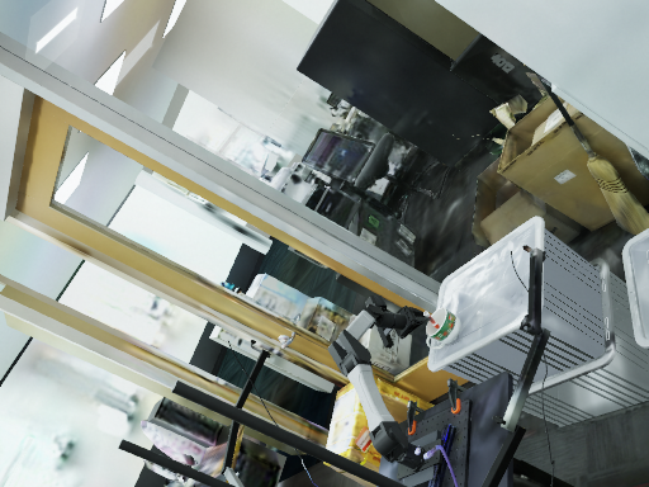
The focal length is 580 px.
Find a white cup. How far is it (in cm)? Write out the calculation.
Position in the image: (443, 334)
Edges: (427, 343), (454, 315)
Apparent size = √((454 − 427)² + (343 − 315)²) = 39 px
Real size ≈ 14.8 cm
Distance = focal length × real size ÷ apparent size = 580 × 14.8 ÷ 39 = 220.1 cm
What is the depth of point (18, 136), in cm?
233.2
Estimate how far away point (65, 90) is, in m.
2.133
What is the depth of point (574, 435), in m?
2.231
